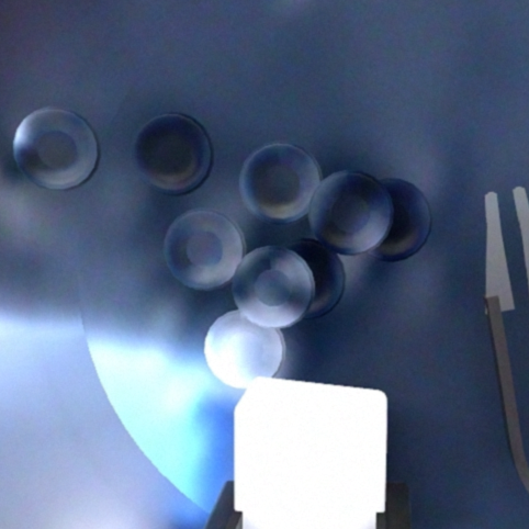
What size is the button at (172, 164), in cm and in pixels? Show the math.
Actual size ≈ 1.9 cm
Endpoints: (172, 112), (172, 196)
Size in pixels = 196 - 112 = 84 px
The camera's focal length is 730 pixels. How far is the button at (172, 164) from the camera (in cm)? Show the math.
Depth = focal length · actual size / size in pixels = 730 · 1.9 / 84 = 16.5 cm
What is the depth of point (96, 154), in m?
0.172
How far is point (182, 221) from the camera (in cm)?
17.2
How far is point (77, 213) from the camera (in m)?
0.176
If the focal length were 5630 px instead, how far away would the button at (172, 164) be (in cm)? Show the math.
Depth = focal length · actual size / size in pixels = 5630 · 1.9 / 84 = 127.3 cm
